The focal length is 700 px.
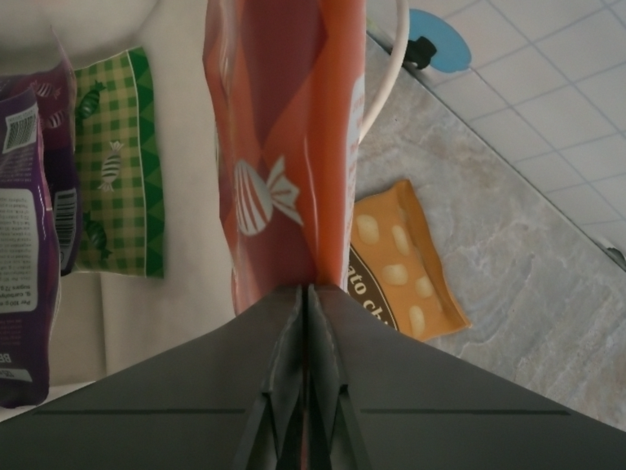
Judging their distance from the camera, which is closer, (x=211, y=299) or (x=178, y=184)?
(x=211, y=299)

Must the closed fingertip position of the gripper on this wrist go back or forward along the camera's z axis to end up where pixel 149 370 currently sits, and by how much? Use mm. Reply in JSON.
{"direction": "back", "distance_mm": 53}

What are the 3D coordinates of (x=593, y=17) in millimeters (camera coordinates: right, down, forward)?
(244, -189, 611)

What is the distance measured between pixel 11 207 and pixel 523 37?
507 millimetres

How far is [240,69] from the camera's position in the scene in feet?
0.334

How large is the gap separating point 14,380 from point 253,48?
0.947ft

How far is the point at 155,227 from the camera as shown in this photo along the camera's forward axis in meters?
0.404

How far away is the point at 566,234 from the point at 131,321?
55.6 cm

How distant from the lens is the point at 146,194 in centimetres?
40.8

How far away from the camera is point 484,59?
0.705 m

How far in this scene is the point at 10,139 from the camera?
1.149ft

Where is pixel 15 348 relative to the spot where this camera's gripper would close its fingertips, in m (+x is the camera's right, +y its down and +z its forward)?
(-0.135, 0.038, 0.213)

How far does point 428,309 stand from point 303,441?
1.776 feet

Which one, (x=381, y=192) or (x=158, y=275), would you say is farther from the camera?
(x=381, y=192)

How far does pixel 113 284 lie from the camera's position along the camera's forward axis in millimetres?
484

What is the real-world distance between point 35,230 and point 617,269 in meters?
0.758

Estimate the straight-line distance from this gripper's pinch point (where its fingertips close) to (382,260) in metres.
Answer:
0.518

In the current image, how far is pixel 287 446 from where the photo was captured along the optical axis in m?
0.090

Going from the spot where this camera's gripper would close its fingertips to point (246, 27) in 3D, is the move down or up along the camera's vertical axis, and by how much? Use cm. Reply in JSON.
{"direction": "up", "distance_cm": 4.2}

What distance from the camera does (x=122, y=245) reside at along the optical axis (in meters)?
0.405

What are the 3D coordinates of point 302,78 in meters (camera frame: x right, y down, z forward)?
(-0.001, -0.020, 0.090)

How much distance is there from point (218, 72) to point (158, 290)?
293 mm

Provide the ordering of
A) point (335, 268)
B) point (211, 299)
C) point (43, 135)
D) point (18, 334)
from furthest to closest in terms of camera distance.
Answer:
point (43, 135), point (211, 299), point (18, 334), point (335, 268)

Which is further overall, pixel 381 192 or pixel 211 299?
pixel 381 192

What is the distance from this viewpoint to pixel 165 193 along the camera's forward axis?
0.405m

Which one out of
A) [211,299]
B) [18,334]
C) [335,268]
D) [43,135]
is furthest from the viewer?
[43,135]

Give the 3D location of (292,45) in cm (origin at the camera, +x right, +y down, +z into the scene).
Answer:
(-0.3, -2.5, 9.1)
